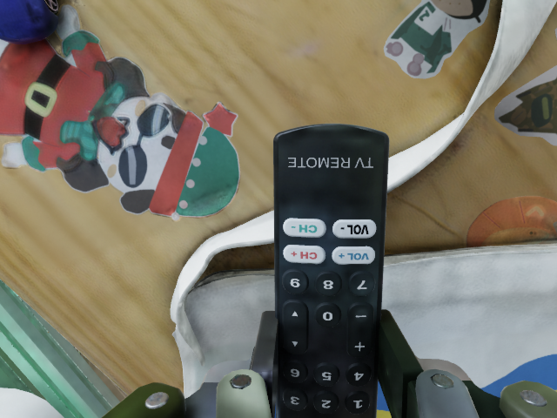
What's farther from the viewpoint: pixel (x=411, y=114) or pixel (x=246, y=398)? pixel (x=411, y=114)
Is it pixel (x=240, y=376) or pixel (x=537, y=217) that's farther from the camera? pixel (x=537, y=217)
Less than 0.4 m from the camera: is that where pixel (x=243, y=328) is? yep
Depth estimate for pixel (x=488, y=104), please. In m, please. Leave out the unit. 0.164
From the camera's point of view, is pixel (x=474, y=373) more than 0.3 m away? nope
